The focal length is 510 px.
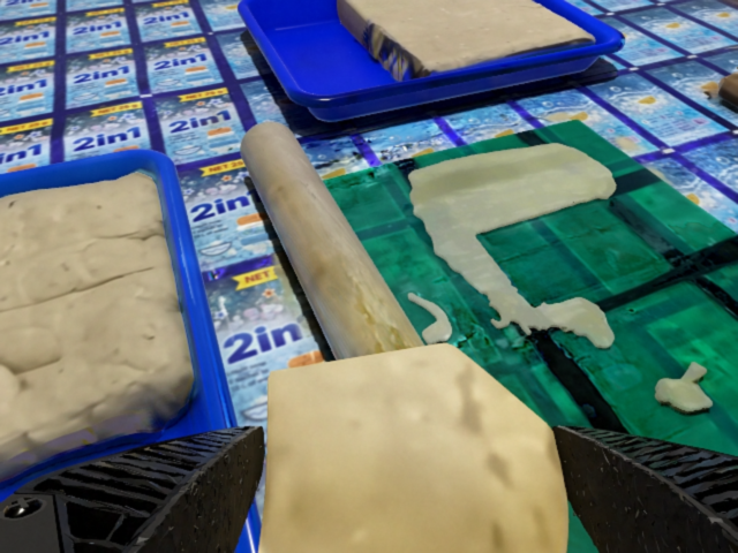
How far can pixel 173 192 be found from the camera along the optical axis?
328 mm

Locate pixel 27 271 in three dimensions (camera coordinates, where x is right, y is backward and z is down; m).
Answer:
(-0.195, -0.293, -0.003)

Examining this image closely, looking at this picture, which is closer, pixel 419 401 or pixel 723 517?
pixel 723 517

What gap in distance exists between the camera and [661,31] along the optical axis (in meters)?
0.597

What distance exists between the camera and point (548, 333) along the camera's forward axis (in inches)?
11.68

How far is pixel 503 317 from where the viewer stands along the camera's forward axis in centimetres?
30.0

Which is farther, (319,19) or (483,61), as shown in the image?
(319,19)

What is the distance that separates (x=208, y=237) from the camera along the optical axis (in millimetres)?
351

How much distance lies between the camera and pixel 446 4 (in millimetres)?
548

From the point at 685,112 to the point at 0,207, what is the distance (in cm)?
55.6

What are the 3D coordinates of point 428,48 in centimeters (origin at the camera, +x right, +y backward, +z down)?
(5.5, -47.5, -21.1)

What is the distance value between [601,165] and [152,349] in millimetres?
350

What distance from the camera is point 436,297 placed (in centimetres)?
31.4

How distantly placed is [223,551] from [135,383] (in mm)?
166

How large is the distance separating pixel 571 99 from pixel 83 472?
507 mm

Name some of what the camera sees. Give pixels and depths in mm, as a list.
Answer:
- rolling pin [364,316]: 251 mm
- dough sheet [438,195]: 377 mm
- blue tray [316,37]: 571 mm
- small dough scrap [685,391]: 264 mm

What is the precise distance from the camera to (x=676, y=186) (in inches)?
15.55

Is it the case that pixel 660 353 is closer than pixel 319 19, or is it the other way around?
pixel 660 353
